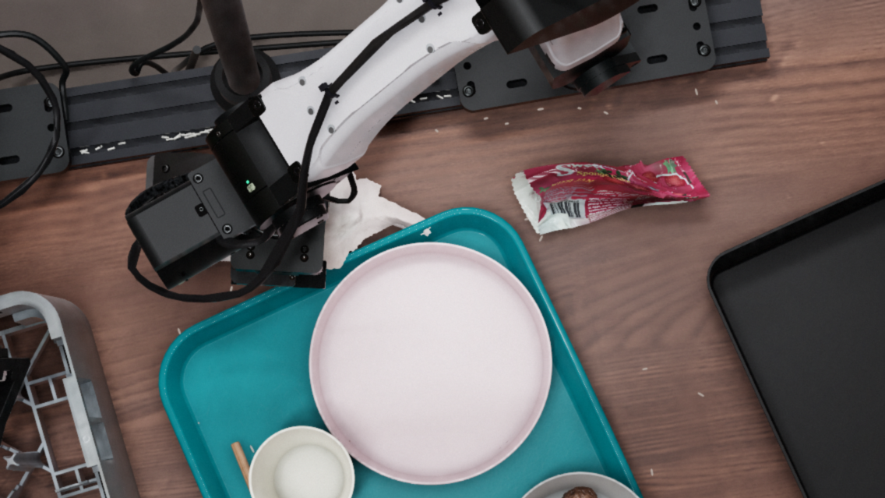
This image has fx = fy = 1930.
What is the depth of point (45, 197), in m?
1.50
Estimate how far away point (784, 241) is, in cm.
150.5
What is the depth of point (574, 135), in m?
1.51
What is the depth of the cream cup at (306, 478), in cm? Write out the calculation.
True size ~ 7.6 cm
Opposite edges: (248, 478), (354, 478)
Apparent size = 354 - 248 = 106 px
Depth = focal length * true size / apparent size = 1930 * 7.6 / 106 = 138.4 cm
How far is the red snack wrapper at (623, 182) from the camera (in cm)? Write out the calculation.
True size ~ 13.5 cm
Opposite edges: (521, 204), (690, 168)
Apparent size = sqrt((690 - 521)**2 + (204 - 168)**2) = 173 px
Depth = focal length * true size / apparent size = 1930 * 13.5 / 173 = 150.6 cm
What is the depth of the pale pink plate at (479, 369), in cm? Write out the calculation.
True size ~ 18.6 cm
Opposite edges: (308, 363), (552, 363)
Apparent size = 552 - 308 = 244 px
Depth = focal length * true size / apparent size = 1930 * 18.6 / 244 = 147.1 cm
